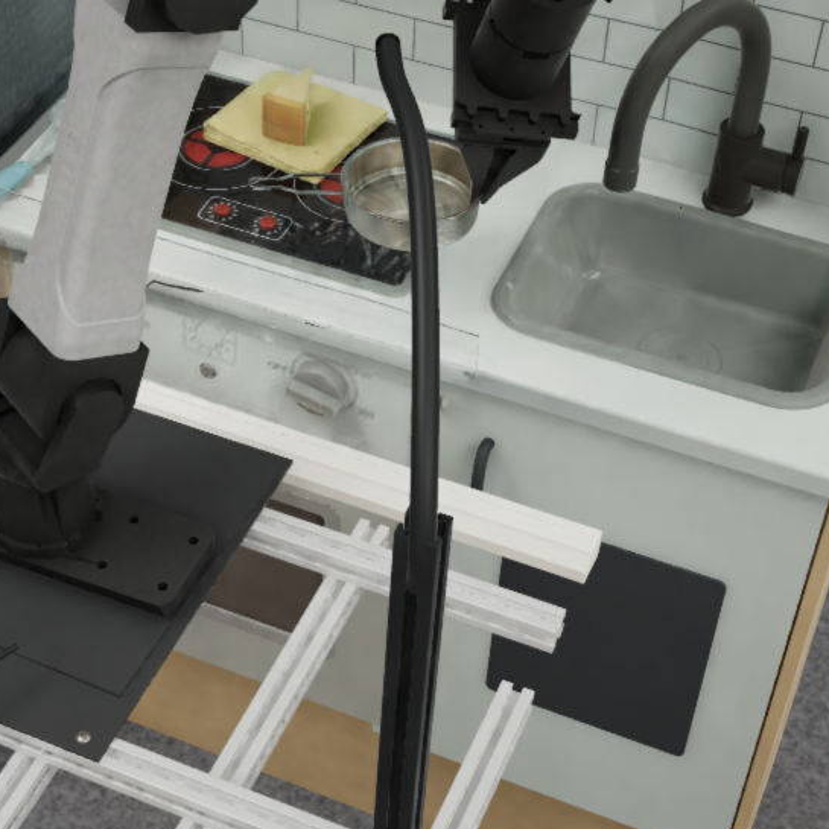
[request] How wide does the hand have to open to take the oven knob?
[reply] 0.04 meters or so.
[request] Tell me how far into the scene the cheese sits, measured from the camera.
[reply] I'd say 1.41 meters.
